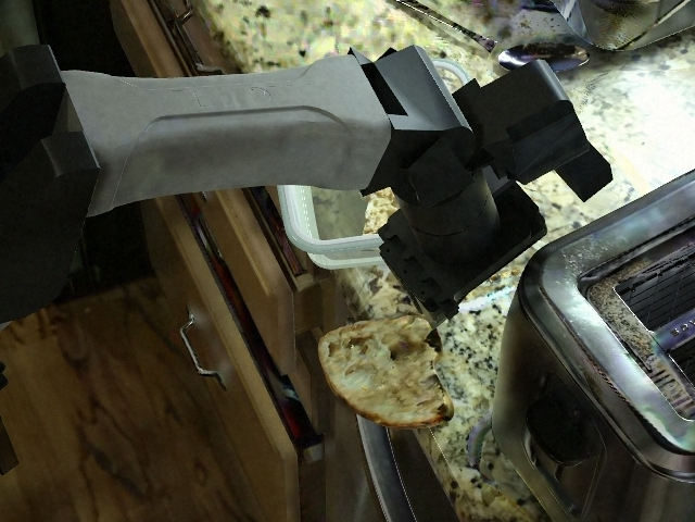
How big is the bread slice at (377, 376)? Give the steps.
Actual size ≈ 7.7 cm
Edge pixels: (330, 386), (434, 365)
Size in the image = √((434 - 330)² + (386 - 365)²) = 106 px
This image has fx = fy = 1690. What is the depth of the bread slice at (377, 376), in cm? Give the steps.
Depth = focal length · actual size / size in the image = 1690 · 7.7 / 106 = 122.8 cm
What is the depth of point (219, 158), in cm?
91.5
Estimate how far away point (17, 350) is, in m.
2.29
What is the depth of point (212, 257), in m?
2.06
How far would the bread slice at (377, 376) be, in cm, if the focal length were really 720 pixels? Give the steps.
Depth = focal length · actual size / size in the image = 720 · 7.7 / 106 = 52.3 cm
